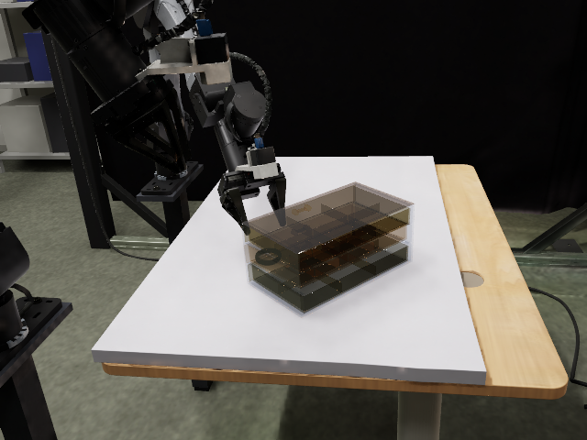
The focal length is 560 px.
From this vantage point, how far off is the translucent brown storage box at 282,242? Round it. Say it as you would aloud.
seventy-six centimetres
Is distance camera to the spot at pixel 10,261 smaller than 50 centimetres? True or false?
false
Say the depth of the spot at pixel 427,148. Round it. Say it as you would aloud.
two hundred eleven centimetres
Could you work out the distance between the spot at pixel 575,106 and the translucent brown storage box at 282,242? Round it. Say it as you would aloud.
one hundred fifty-nine centimetres
